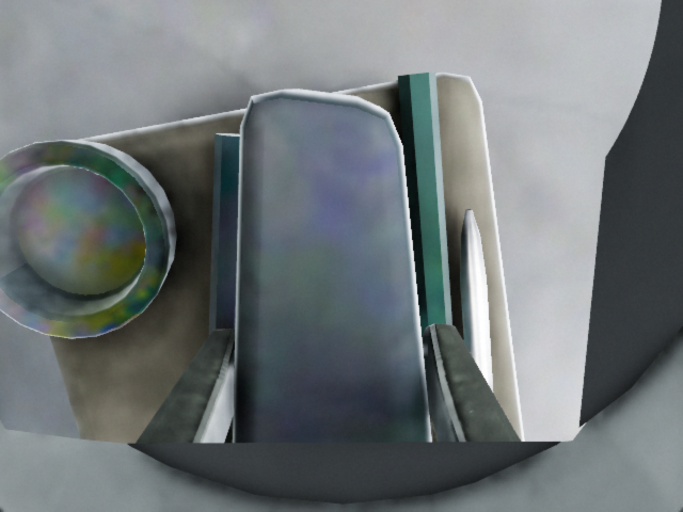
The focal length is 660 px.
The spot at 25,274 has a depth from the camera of 145 mm.
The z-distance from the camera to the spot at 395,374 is 102 mm.
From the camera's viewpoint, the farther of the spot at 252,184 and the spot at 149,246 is the spot at 149,246.
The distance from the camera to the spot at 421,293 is 148 mm.
